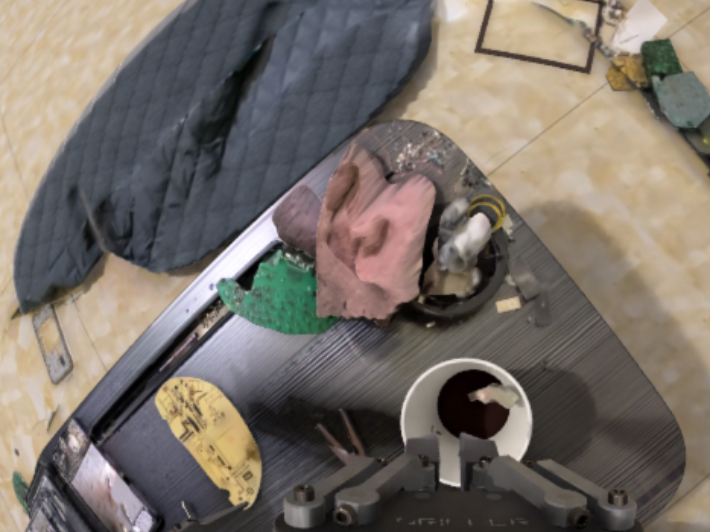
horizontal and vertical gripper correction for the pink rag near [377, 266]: Left 4.4 cm / up 8.4 cm.
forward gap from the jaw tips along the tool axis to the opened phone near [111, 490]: 18.5 cm.
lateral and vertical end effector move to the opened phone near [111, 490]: Left 32.9 cm / down 13.2 cm.
